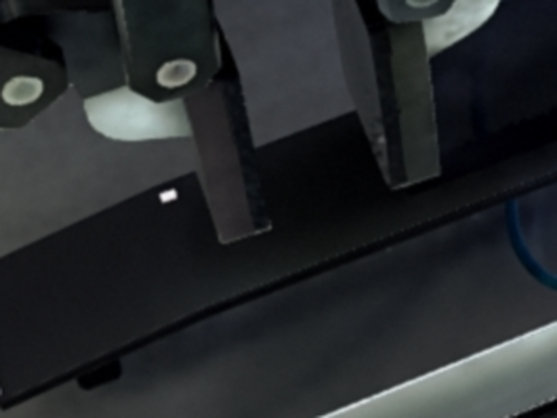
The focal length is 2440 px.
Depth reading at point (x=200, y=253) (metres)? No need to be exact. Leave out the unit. 1.3
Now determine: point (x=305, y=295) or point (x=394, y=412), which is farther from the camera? point (x=305, y=295)
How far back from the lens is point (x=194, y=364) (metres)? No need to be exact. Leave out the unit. 1.5
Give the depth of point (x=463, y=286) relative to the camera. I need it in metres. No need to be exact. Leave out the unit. 1.5
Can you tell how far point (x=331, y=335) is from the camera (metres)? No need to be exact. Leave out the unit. 1.5
